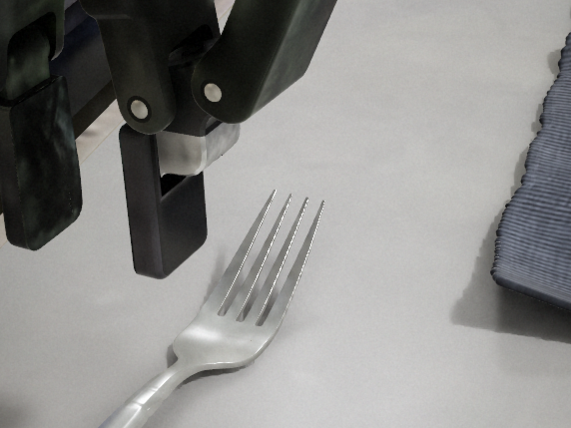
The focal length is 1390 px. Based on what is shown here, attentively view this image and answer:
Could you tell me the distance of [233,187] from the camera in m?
0.48

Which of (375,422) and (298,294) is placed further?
(298,294)

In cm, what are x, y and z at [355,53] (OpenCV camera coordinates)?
(3.0, -6.8, 58.3)

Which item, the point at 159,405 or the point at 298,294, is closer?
the point at 159,405

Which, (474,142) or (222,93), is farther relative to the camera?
(474,142)

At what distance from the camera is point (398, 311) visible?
410mm

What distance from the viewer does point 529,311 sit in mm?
408

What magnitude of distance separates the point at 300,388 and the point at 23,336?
0.09m

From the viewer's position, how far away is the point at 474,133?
51.4 cm

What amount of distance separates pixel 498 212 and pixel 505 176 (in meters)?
0.03

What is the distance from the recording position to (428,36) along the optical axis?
59.9 cm

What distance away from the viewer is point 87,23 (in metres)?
0.69

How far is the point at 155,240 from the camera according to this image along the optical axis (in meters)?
0.30

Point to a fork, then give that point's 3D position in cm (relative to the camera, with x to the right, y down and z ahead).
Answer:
[205,341], at (-2.3, 3.6, 39.4)

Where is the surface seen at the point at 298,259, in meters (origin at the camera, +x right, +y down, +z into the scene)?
(0.004, 0.014, 0.411)

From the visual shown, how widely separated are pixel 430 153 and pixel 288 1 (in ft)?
0.83

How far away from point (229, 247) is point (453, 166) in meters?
0.10

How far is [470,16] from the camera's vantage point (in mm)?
619
